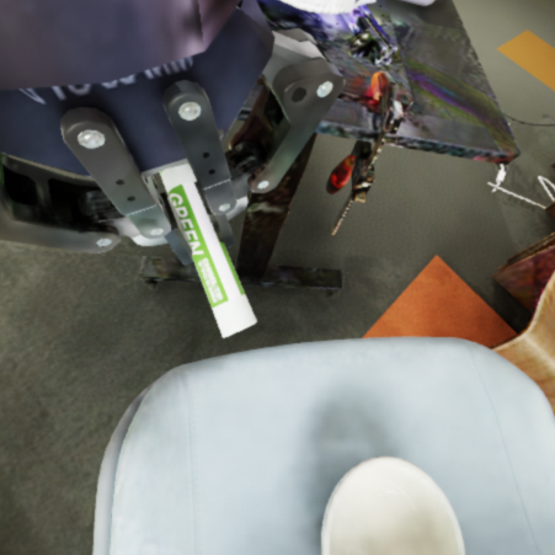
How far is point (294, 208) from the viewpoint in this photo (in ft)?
4.013

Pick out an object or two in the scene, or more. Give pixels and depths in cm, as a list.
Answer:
- white bowl (371, 553): 36.0 cm

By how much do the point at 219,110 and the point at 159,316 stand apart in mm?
975

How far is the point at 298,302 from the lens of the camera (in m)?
1.093

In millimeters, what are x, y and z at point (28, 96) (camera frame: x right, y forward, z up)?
(-56, 74, 42)

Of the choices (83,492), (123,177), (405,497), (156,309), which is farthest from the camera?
(156,309)

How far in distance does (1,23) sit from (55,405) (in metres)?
1.041

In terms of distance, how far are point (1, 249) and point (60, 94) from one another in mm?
1180

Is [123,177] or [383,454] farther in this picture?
[383,454]

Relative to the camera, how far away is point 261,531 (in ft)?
1.157

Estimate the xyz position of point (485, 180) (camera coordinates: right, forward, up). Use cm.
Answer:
(101.2, 147.4, 47.7)

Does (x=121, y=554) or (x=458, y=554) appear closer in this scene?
(x=121, y=554)

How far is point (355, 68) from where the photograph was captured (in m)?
0.369

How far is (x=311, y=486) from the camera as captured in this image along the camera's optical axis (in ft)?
1.227

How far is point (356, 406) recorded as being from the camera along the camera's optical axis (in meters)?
0.410

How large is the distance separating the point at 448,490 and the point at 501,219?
1.393 meters

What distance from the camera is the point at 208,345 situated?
1001 millimetres

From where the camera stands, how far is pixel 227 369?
0.405 m
